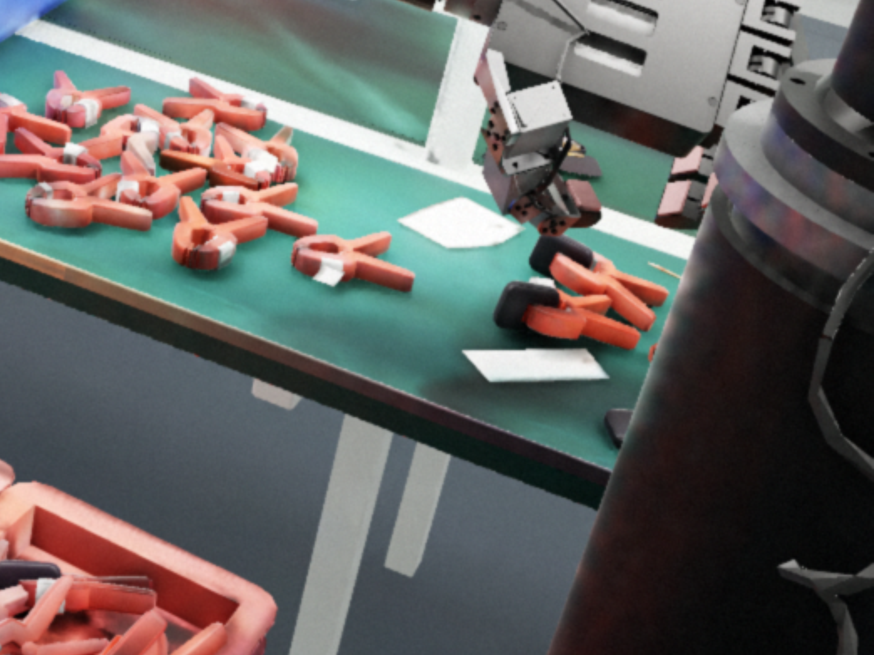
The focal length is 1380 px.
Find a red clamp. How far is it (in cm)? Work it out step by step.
Location: (642, 292)
Opposite edges: (554, 258), (647, 306)
Span in the image = √((647 − 554)² + (306 − 258)²) = 105 px
Real span ≈ 7.1 cm
Depth = focal length × real span ÷ span in the image = 1380 × 7.1 ÷ 105 = 93.3 cm
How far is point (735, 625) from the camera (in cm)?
55.1
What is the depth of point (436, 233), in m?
1.005
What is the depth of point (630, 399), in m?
0.862
